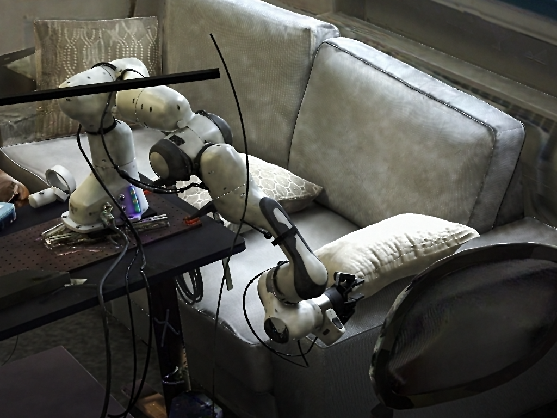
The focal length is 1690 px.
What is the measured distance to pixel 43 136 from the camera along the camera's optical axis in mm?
5814

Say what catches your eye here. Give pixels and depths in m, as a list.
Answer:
- thick grey cable [125, 239]: 4.154 m
- white vr controller [51, 177]: 4.553 m
- thin black cable [127, 293]: 4.019 m

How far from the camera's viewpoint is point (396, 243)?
429.0 cm

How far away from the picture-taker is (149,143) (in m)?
5.773

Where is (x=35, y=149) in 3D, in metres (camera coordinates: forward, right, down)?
(5.746, -0.829, -0.201)

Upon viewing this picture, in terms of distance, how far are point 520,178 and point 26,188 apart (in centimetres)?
179.0

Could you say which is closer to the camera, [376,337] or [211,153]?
[211,153]

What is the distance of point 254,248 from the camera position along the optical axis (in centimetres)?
489.8

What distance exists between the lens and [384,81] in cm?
497.3

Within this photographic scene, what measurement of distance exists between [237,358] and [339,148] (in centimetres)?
87.8

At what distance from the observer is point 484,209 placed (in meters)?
4.621

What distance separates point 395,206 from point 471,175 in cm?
30.3

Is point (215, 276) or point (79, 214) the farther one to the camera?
point (215, 276)

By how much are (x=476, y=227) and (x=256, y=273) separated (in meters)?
0.626

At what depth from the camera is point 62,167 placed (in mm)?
4509

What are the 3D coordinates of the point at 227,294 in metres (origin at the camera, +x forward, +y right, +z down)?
(4.638, -0.140, 0.235)

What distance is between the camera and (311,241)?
4.935 m

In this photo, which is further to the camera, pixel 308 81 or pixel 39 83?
pixel 39 83
